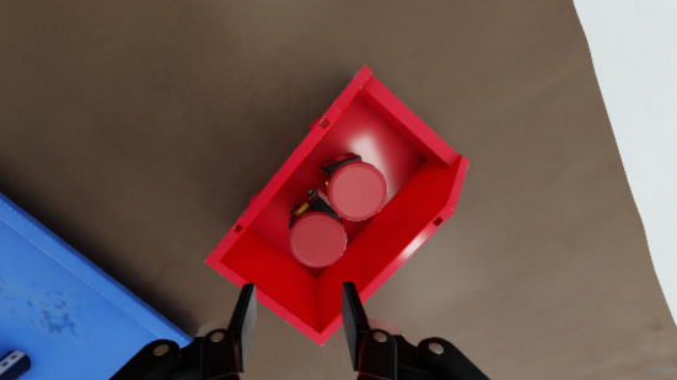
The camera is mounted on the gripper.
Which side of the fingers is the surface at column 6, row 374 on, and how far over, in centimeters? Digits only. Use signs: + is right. -29.8
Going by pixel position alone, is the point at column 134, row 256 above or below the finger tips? Above
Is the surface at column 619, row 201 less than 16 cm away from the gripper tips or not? Nope
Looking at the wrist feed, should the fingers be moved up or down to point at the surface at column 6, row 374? down
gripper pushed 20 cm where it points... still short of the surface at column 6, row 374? Nope
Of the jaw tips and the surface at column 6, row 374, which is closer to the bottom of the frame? The surface at column 6, row 374
